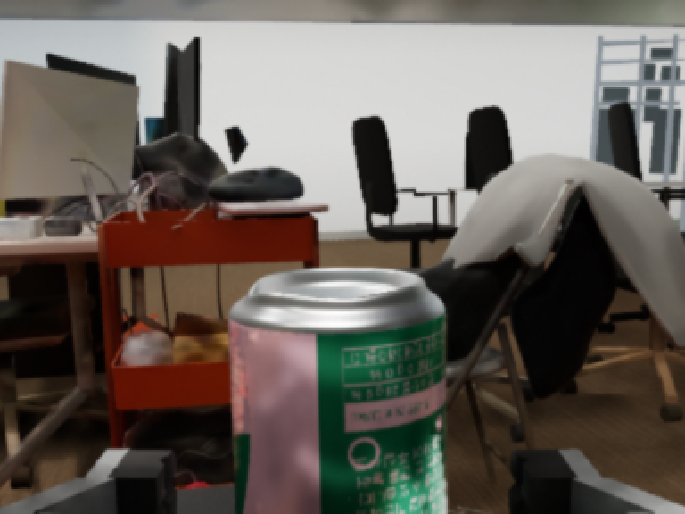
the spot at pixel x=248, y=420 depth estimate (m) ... 0.165
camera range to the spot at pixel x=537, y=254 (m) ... 1.511
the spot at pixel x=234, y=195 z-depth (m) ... 1.562
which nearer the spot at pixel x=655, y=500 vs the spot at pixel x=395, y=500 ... spot at pixel x=655, y=500
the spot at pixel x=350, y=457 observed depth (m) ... 0.156
